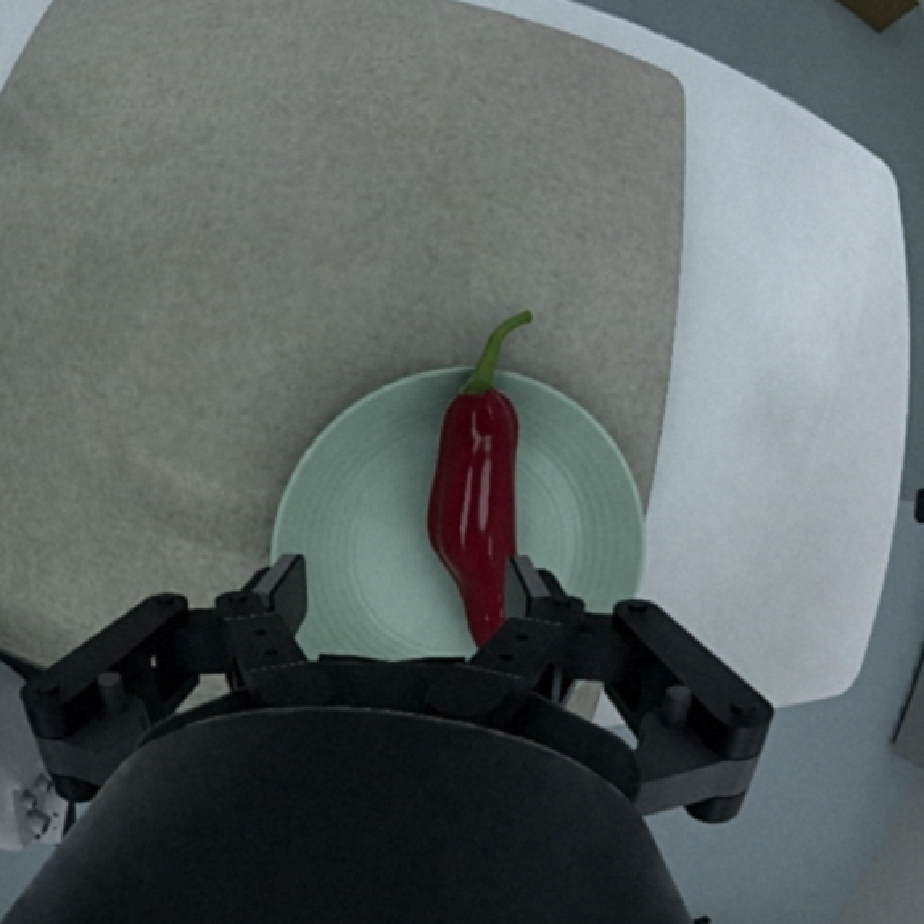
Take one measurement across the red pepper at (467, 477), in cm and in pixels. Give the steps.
Physical size: about 3.9 cm
Opposite edges: (433, 475), (515, 480)
Size in the image = sqrt((515 - 433)^2 + (480 - 475)^2) = 82 px
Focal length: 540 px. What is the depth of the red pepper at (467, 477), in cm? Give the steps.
Distance from the camera = focal length * physical size / size in the image = 540 * 3.9 / 82 = 25.7 cm
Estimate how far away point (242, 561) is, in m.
0.273
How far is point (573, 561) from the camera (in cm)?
29.0
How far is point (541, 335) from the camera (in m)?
0.304
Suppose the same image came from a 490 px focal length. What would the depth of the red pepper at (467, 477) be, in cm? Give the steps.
Distance from the camera = focal length * physical size / size in the image = 490 * 3.9 / 82 = 23.3 cm
